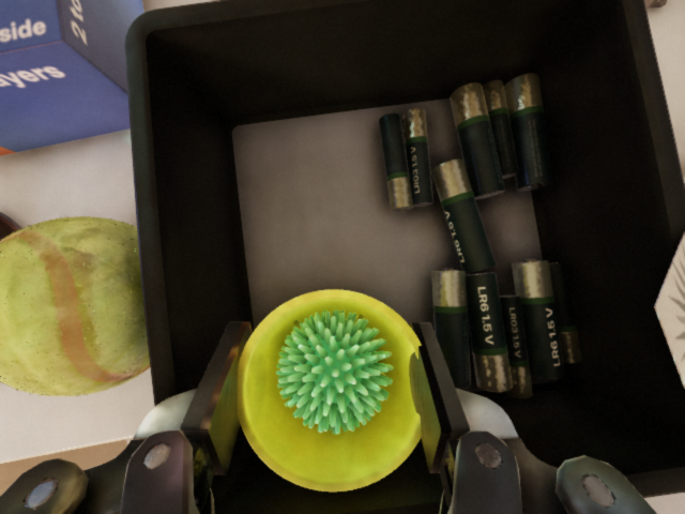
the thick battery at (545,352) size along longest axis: 5 centimeters
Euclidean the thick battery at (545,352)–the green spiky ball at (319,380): 10 centimeters
